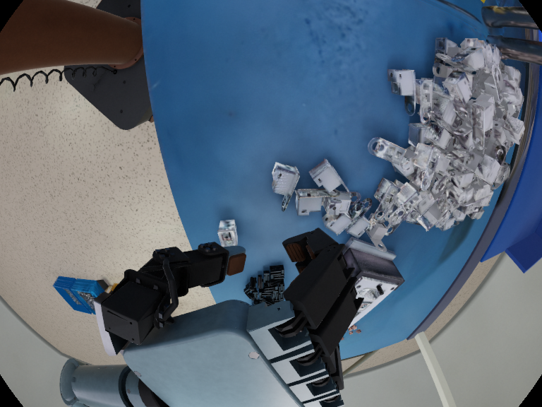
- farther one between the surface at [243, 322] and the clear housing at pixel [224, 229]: the clear housing at pixel [224, 229]
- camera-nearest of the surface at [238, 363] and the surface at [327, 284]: the surface at [238, 363]
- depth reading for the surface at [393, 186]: 210 millimeters
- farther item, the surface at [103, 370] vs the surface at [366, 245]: the surface at [366, 245]
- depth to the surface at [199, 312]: 110 millimeters
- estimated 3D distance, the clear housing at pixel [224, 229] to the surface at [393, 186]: 184 millimeters
